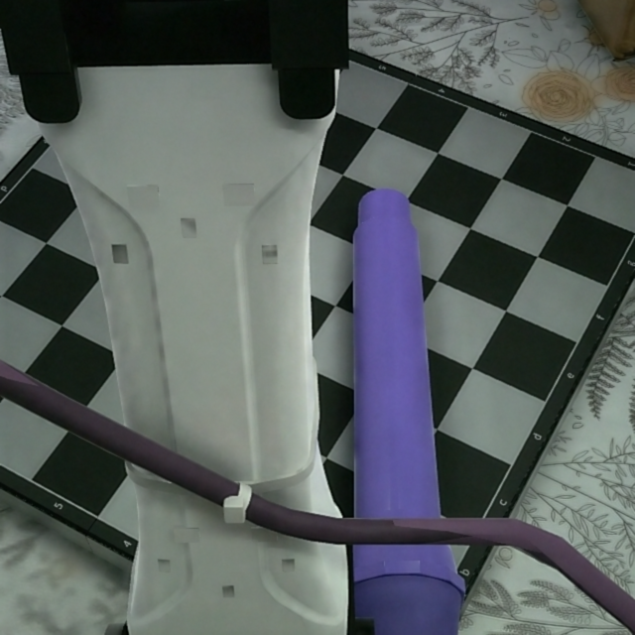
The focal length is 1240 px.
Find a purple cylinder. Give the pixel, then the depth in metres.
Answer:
(386,355), 0.530 metres

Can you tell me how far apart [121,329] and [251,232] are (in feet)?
0.137

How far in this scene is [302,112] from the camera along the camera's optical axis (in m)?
0.245

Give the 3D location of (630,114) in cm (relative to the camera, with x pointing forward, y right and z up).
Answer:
(67.7, 17.1, 11.1)

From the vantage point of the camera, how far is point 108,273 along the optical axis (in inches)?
10.90

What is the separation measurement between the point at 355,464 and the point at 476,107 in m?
0.233

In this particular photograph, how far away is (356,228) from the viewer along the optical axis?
0.585 metres

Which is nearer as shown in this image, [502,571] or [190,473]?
[190,473]

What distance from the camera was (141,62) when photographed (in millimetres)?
244

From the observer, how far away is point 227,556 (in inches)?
12.93

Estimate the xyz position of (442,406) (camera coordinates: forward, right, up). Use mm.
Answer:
(556, 56, -40)

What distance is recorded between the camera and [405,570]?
462 mm

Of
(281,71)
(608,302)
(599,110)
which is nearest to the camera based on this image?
(281,71)

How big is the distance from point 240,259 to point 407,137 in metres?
0.387

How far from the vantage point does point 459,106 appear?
2.151ft

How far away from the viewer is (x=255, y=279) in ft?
0.905

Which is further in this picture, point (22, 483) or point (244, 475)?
point (22, 483)

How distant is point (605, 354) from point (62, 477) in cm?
26.0
